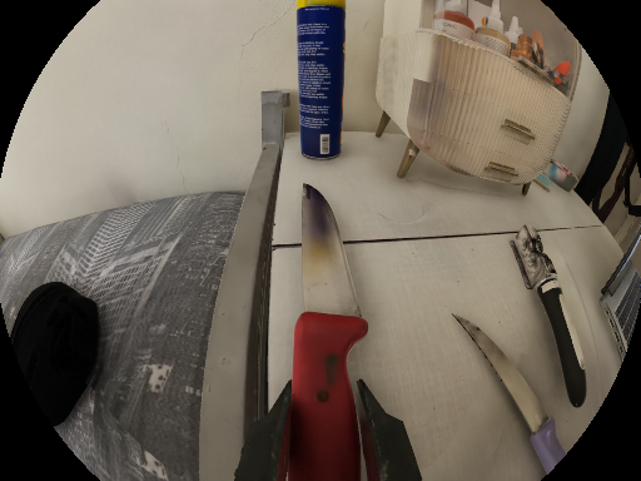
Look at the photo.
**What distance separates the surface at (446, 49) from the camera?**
About 127 mm.

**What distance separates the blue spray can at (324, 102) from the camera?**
About 227 mm.

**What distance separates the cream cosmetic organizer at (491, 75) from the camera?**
About 128 mm.

